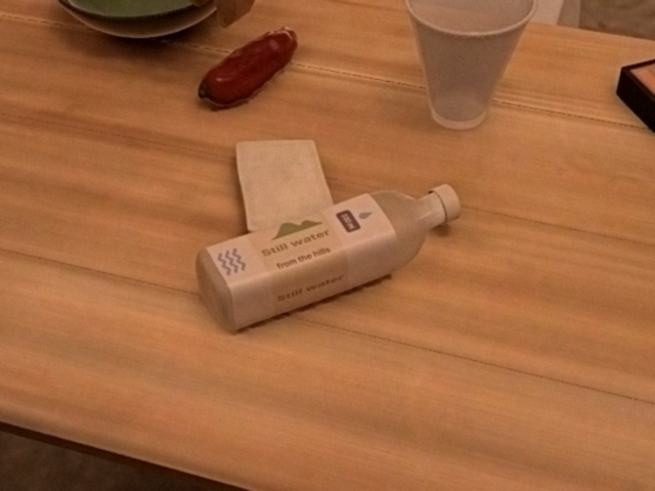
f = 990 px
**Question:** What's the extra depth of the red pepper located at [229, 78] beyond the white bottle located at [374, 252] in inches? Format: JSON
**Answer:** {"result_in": 7.4}

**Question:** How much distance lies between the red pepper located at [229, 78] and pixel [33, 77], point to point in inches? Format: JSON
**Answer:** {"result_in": 8.4}

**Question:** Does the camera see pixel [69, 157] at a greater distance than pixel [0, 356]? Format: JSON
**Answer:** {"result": true}

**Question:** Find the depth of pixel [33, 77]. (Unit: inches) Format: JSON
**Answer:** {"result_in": 38.8}

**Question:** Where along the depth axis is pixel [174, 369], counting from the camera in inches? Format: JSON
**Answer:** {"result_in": 28.1}

